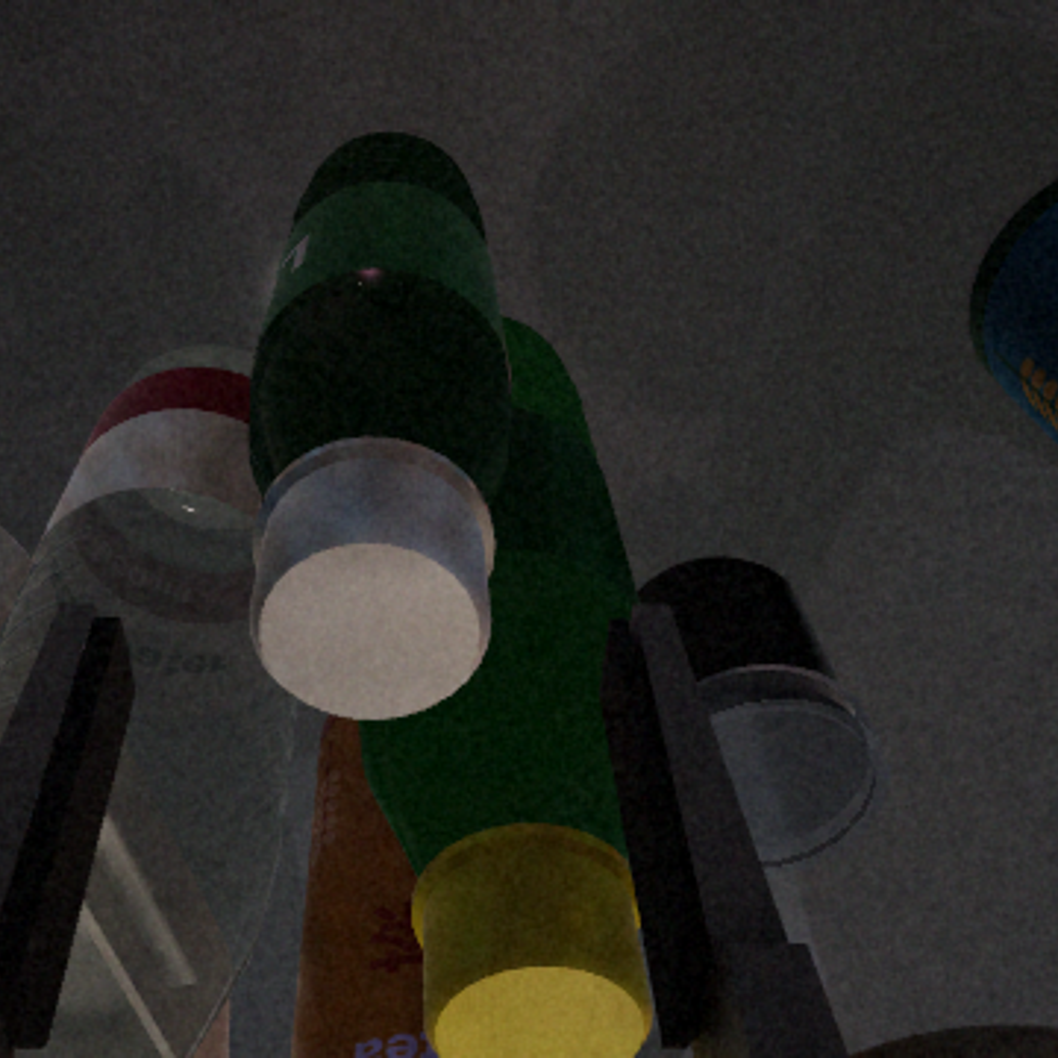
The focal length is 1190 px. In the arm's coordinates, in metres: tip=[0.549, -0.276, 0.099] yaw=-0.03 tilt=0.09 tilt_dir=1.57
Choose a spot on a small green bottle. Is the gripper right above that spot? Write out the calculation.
Small green bottle: at (362, 474)
Where the gripper would land: (367, 615)
Gap right in the picture ~ -0.001 m
Gap up in the picture ~ 0.012 m
Picture right, in the arm's axes = (cos(yaw), sin(yaw)) = (cos(-0.03), sin(-0.03)) = (1.000, -0.030)
Picture up, in the arm's axes = (-sin(yaw), cos(yaw)) = (0.030, 1.000)
Move = gap right * picture right + gap up * picture up = -0.001 * (1.000, -0.030) + 0.012 * (0.030, 1.000) = (-0.001, 0.012) m
Goal = tip + move = (0.549, -0.276) + (-0.001, 0.012) = (0.548, -0.264) m
Distance to move = sqrt((-0.001)**2 + 0.012**2) = 0.012 m
Lined up (within 0.02 m)? 0.012 < 0.02, so yes
